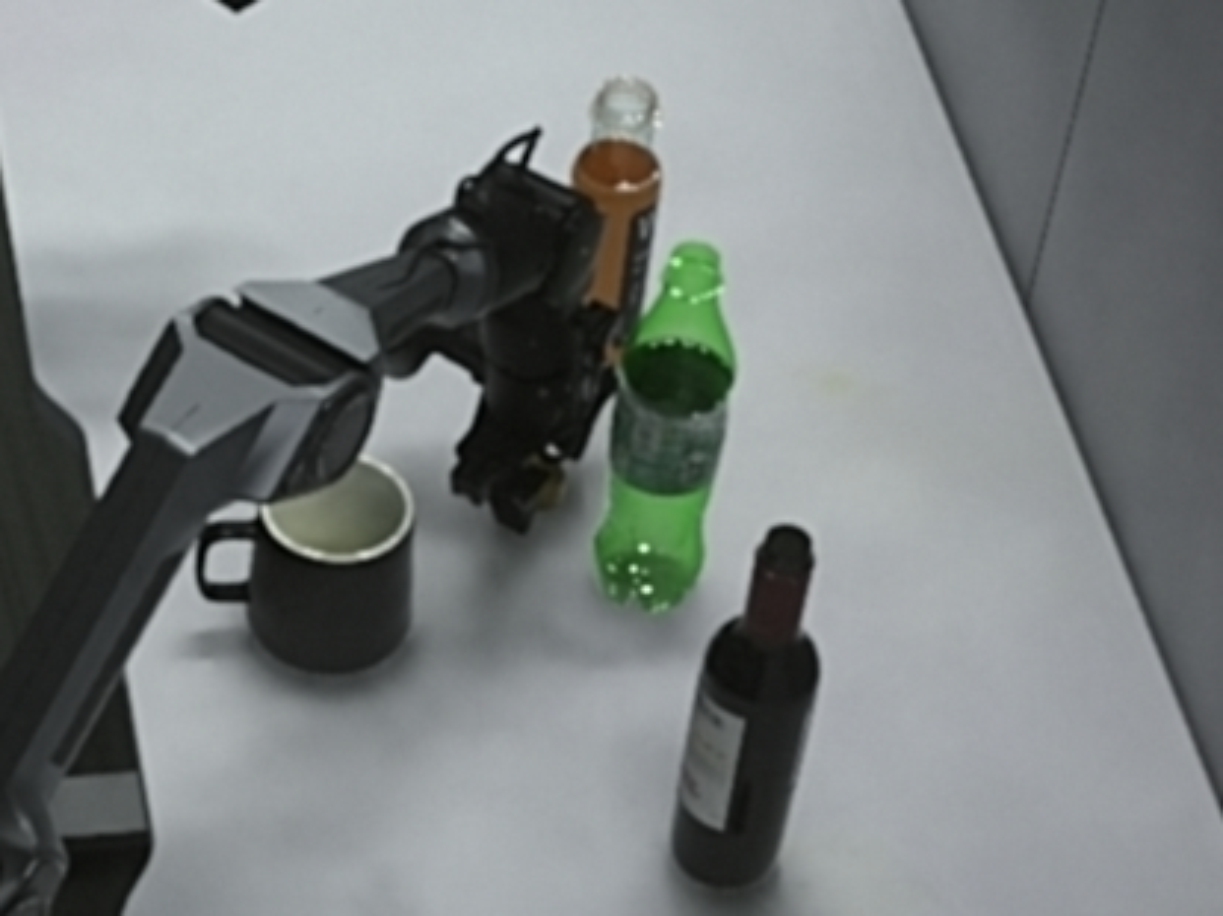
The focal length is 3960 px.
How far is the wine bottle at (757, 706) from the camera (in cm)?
199.6
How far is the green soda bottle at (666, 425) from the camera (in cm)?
213.2
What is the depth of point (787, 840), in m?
2.121
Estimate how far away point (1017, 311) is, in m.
2.407
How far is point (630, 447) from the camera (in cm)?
212.9
